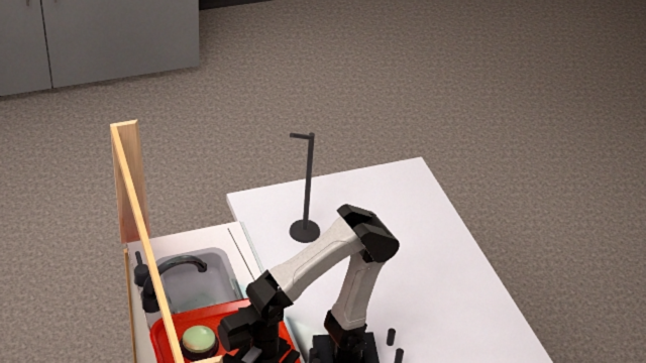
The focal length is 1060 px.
1. depth from camera for point (14, 237)
[m] Just the number.
3.63
2. Is point (354, 239) or point (561, 251) the nearer one?
point (354, 239)
3. Tell me the distance between the camera and point (31, 243). [m] Just the number.
3.61
4. What depth would a depth sensor at the camera report for point (471, 220), in m? Just the number.
3.83
